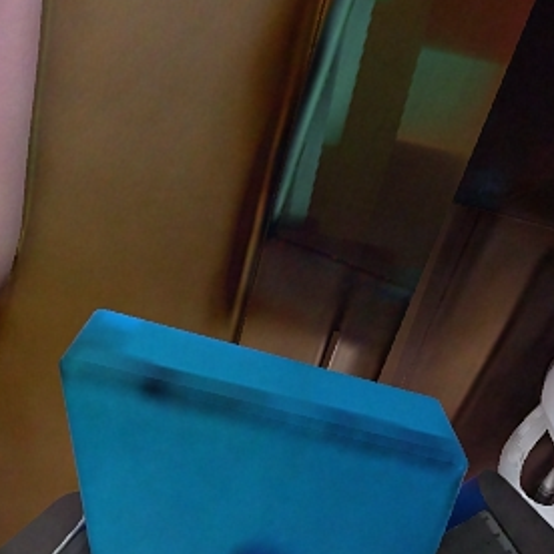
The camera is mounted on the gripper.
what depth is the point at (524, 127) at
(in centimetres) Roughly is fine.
21 centimetres

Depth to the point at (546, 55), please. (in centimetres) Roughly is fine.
20 centimetres

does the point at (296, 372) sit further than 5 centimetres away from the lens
Yep

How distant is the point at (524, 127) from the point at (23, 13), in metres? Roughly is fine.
0.20 metres

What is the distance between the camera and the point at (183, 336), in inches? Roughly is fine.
4 inches

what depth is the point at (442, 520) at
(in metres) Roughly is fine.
0.10 metres

